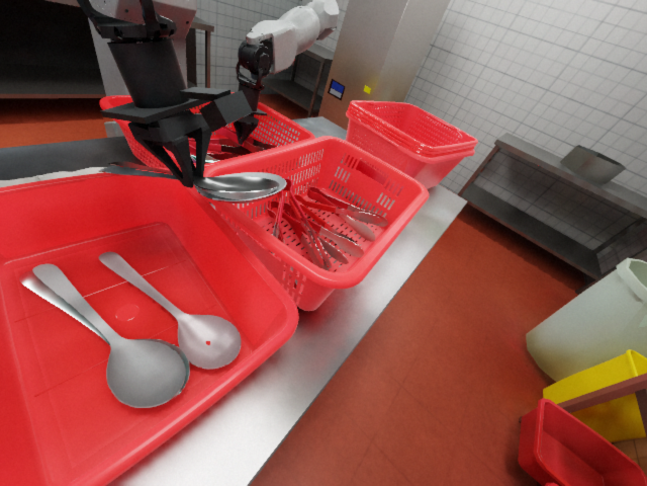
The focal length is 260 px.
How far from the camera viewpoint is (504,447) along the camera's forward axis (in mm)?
1226

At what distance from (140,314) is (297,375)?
0.251 metres

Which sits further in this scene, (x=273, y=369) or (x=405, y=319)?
(x=405, y=319)

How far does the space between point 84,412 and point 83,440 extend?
2.8cm

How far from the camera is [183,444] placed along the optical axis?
29.1 centimetres

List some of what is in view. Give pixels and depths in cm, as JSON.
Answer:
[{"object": "steel serving spoon", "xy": [238, 187], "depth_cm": 34.3}, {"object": "nested red basket", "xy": [406, 120], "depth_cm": 111.6}]

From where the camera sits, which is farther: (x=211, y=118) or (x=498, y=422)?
(x=498, y=422)

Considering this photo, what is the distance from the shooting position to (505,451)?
1.214 metres

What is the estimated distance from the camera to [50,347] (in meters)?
0.309

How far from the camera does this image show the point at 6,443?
225mm

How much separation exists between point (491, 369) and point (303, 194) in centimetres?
155.7

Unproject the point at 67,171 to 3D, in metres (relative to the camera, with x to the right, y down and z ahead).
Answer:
(-0.550, -0.152, 0.529)

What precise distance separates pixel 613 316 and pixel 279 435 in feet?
5.861

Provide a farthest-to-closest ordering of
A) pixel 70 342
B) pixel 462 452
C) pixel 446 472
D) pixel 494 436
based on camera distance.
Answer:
pixel 494 436 → pixel 462 452 → pixel 446 472 → pixel 70 342

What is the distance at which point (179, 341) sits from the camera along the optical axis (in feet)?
1.146

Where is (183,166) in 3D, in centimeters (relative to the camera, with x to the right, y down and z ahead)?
(-17.0, -9.2, 30.3)

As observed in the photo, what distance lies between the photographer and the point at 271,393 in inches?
14.06

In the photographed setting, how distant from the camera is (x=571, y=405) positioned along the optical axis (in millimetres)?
1155
